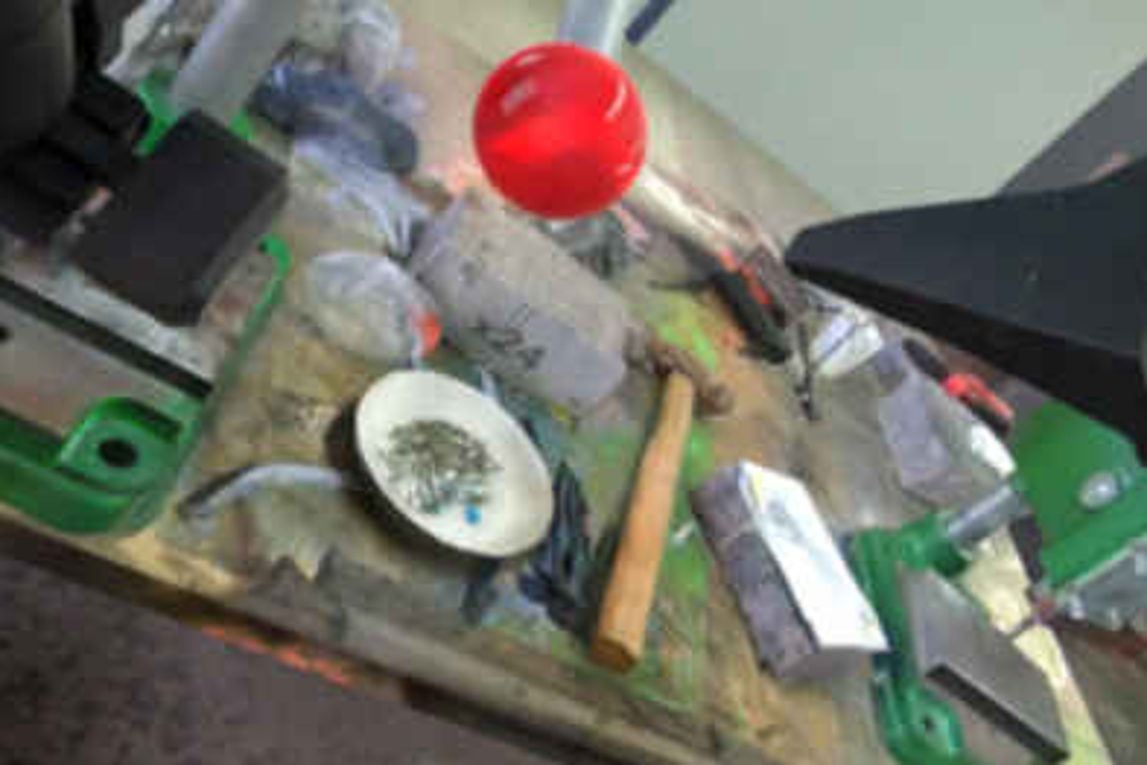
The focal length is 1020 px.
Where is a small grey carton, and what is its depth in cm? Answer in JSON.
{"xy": [544, 343], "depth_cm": 64.6}
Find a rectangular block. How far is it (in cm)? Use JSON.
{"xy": [719, 515], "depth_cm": 71.5}
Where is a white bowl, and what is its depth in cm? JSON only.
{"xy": [506, 442], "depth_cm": 60.1}
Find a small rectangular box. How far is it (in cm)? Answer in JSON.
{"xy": [792, 512], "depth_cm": 73.5}
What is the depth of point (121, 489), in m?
0.396
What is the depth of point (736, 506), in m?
0.707
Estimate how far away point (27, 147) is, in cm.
31.0
